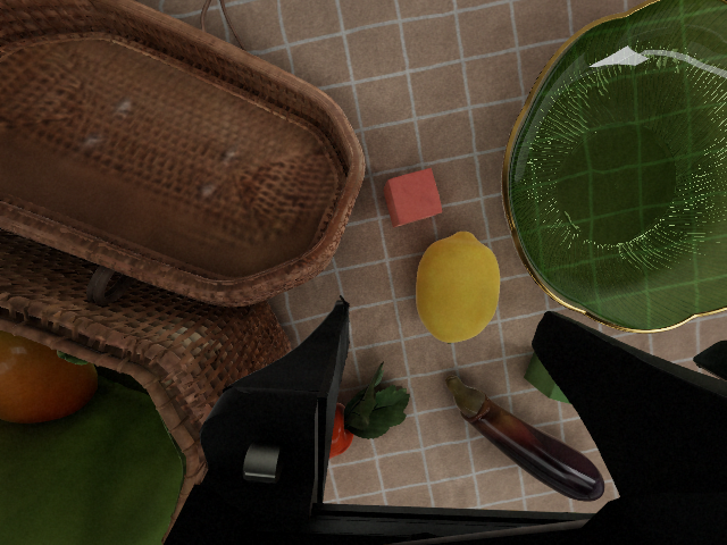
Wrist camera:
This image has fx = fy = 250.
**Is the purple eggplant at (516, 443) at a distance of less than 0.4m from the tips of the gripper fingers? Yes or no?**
Yes

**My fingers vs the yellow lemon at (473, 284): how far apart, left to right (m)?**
Something like 0.037m right.

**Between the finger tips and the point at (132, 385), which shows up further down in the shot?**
The point at (132, 385) is further down in the shot.

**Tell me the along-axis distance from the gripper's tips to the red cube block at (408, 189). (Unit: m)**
About 0.102m.

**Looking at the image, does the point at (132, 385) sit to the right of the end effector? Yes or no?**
No

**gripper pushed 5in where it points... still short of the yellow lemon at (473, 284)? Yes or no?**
No

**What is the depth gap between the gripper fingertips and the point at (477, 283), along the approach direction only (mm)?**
55mm.

